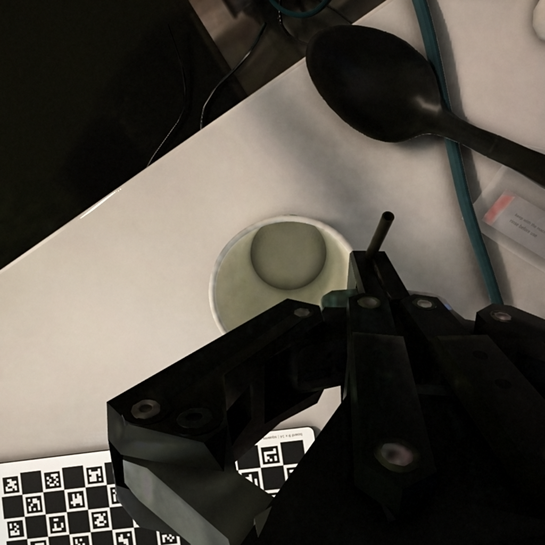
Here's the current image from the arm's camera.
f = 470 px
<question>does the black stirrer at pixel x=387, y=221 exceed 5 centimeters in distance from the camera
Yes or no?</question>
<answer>Yes.</answer>
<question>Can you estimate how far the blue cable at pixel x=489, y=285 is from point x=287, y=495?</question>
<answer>roughly 33.0 centimeters</answer>
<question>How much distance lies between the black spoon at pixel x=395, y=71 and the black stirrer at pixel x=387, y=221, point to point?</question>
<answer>My estimate is 23.6 centimeters.</answer>
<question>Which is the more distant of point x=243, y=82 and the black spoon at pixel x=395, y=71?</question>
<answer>Looks like point x=243, y=82.</answer>
